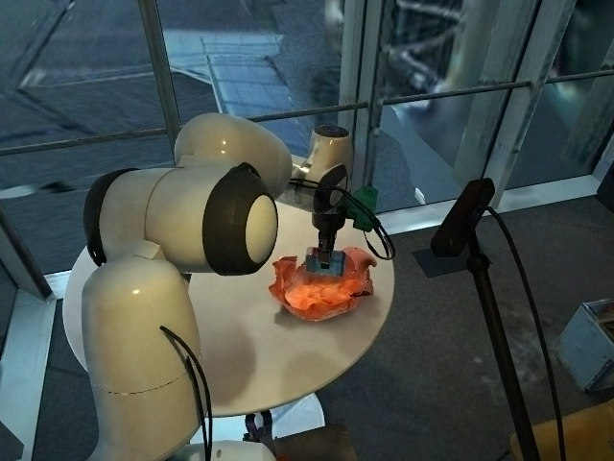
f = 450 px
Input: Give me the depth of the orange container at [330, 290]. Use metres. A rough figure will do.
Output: 1.2
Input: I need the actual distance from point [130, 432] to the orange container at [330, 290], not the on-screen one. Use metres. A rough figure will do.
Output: 0.8
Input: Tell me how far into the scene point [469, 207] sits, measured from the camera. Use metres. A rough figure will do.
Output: 0.6
